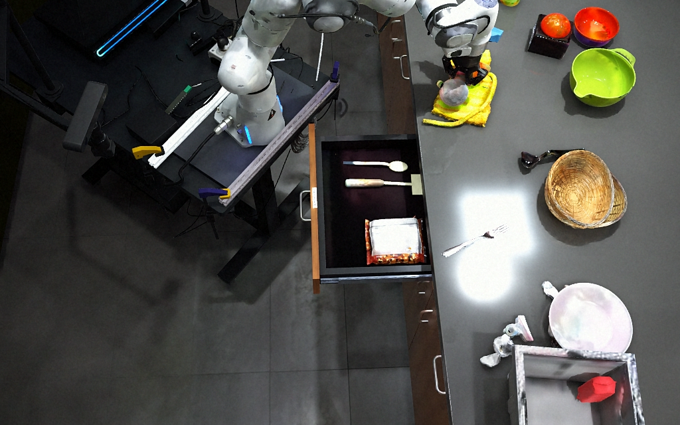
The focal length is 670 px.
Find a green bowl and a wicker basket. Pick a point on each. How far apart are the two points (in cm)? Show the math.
Green bowl: at (599, 80), depth ≈ 207.4 cm
Wicker basket: at (589, 196), depth ≈ 187.1 cm
Difference in the image plane ≈ 38.4 cm
Depth difference = 207.4 - 187.1 = 20.3 cm
Total distance = sqrt(difference in the image plane^2 + depth difference^2) = sqrt(38.4^2 + 20.3^2) = 43.4 cm
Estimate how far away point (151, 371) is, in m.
2.547
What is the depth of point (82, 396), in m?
2.499
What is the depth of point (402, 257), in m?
1.878
